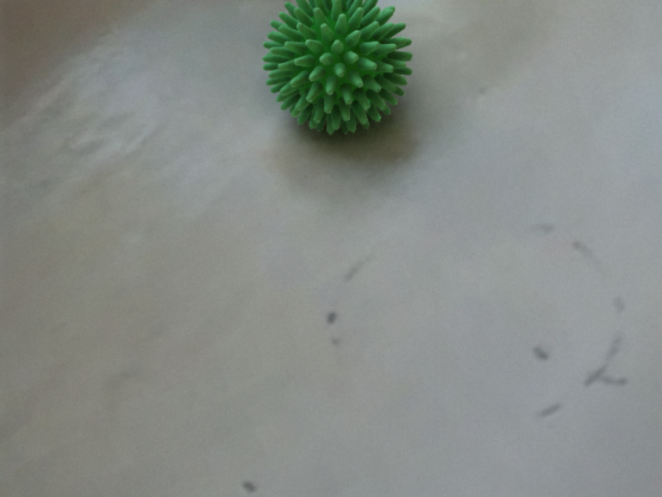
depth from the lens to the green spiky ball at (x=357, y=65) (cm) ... 64.0
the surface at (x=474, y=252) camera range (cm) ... 62.3
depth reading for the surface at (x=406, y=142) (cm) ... 65.5
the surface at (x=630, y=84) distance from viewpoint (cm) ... 66.7
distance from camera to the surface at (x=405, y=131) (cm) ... 65.9
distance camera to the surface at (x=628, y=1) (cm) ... 69.4
